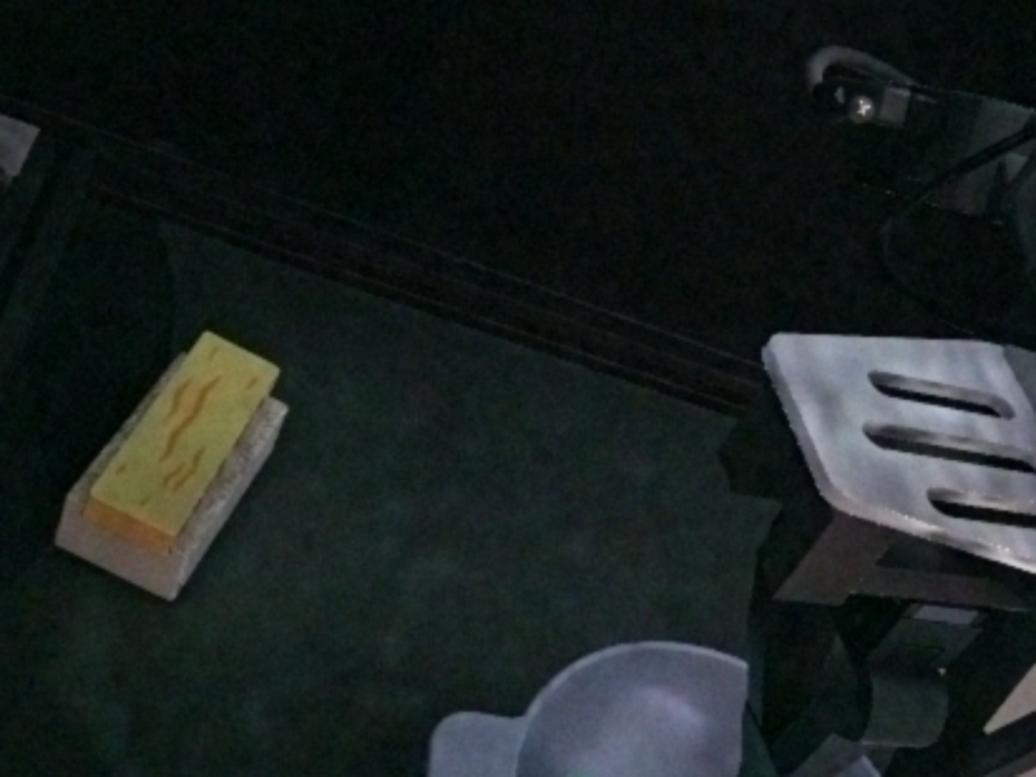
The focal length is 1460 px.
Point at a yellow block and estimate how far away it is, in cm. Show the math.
Position in the image: (187, 413)
Endpoints: (105, 570), (248, 352)
Size in pixels = sqrt((248 - 105)^2 + (570 - 352)^2) = 261 px
Real size ≈ 7.7 cm
Distance = focal length * real size / size in pixels = 1460 * 7.7 / 261 = 43.1 cm
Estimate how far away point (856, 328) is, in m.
0.58
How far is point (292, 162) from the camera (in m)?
0.52
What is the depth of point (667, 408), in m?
0.56
